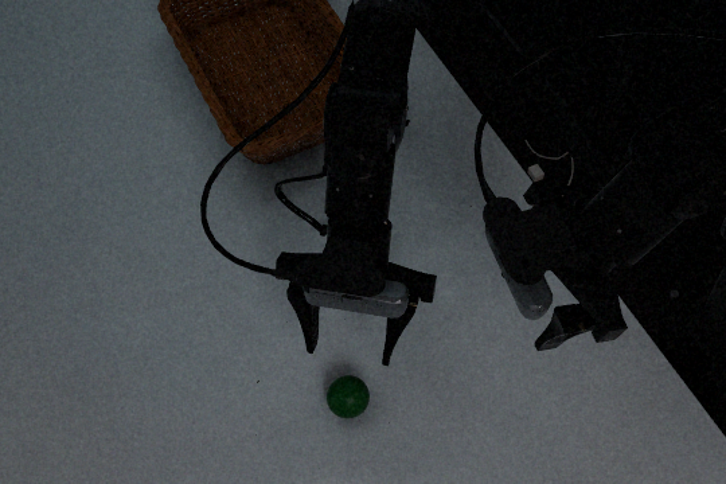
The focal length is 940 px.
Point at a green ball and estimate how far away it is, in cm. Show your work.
Position in the image: (348, 389)
Endpoints: (332, 412), (362, 381)
Span in pixels = sqrt((362 - 332)**2 + (412 - 381)**2) = 43 px
Real span ~ 4.2 cm
Distance from the camera = focal length * real span / span in pixels = 940 * 4.2 / 43 = 91.8 cm
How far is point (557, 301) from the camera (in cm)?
100.4
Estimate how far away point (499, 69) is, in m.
1.19
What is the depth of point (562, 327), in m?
0.74
